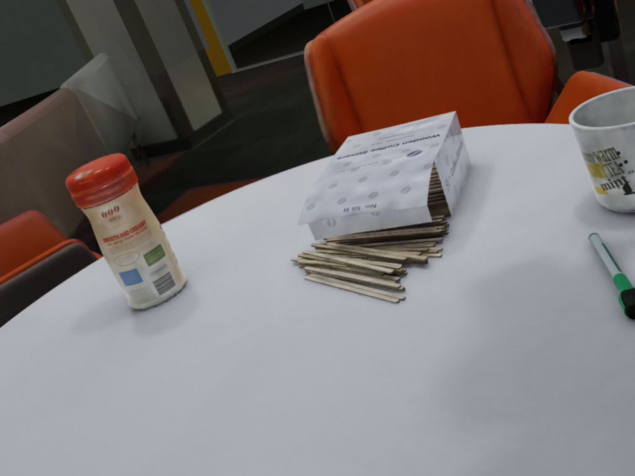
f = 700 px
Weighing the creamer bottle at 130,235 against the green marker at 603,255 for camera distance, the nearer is the green marker.
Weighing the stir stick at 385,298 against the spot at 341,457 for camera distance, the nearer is the spot at 341,457.
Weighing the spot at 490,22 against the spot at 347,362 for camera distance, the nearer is the spot at 347,362.
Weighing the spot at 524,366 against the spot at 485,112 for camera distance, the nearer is the spot at 524,366.
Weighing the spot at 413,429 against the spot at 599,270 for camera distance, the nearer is the spot at 413,429.
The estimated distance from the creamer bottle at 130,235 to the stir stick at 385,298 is 12 inches.
